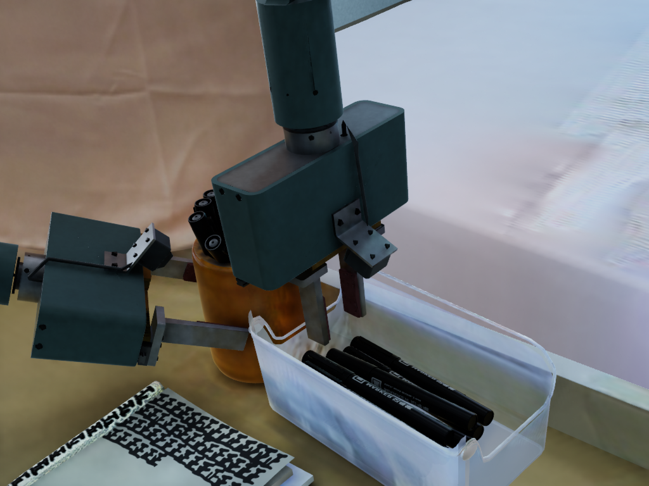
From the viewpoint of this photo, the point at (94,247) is 0.688 m away.
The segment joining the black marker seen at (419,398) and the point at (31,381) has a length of 0.340 m.
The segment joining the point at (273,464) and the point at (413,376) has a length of 0.135 m.
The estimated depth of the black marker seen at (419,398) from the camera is 0.635 m.
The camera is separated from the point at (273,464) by 0.601 m.
